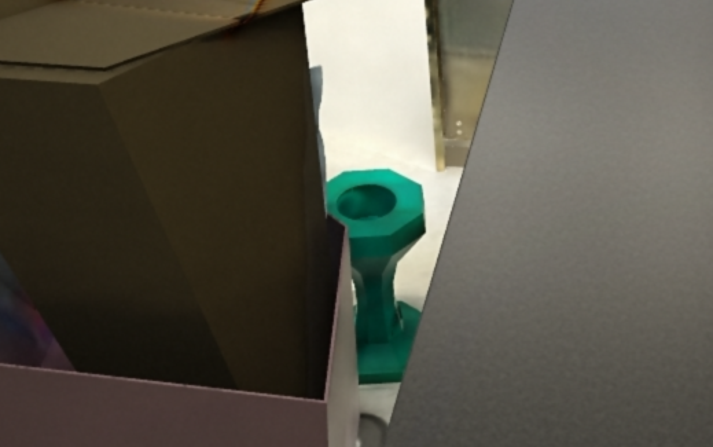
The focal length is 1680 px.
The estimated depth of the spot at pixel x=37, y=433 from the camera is 1.66 m.
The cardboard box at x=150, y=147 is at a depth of 1.54 m.
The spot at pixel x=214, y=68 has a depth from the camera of 1.56 m.
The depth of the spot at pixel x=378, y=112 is 2.40 m.
